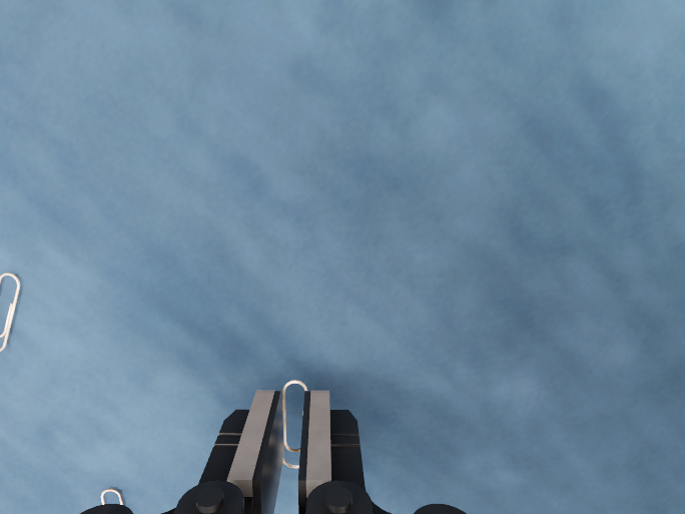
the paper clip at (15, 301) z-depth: 14.1 cm
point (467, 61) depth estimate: 12.7 cm
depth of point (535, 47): 12.6 cm
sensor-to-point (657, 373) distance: 15.2 cm
